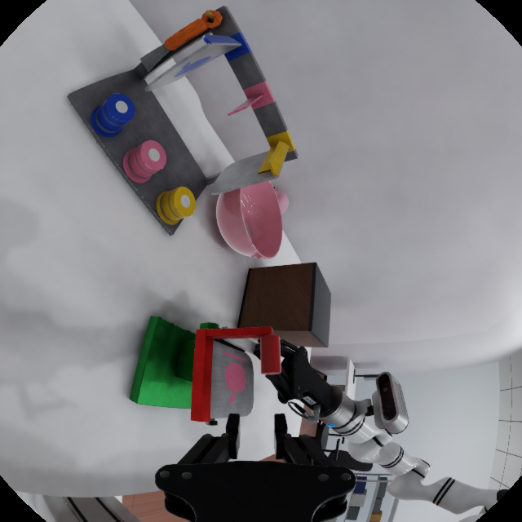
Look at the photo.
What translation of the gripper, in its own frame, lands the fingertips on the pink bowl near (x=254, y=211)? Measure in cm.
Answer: Left: 0.9 cm, up: 22.7 cm, forward: 29.0 cm.
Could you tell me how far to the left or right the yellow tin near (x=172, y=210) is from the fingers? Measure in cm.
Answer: Left: 10.0 cm.
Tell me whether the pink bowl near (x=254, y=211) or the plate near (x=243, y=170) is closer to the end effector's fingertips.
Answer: The plate.
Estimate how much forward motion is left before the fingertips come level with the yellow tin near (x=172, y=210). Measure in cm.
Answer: 10.6 cm.
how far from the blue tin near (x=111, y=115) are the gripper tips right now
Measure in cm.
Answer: 29.6 cm.
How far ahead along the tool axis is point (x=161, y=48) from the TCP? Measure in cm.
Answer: 1.6 cm.
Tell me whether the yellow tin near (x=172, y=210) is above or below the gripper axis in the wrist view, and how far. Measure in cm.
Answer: Up: 17.9 cm.
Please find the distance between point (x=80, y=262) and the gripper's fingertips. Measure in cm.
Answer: 20.3 cm.
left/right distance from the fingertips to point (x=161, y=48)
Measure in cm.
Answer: Left: 11.5 cm.
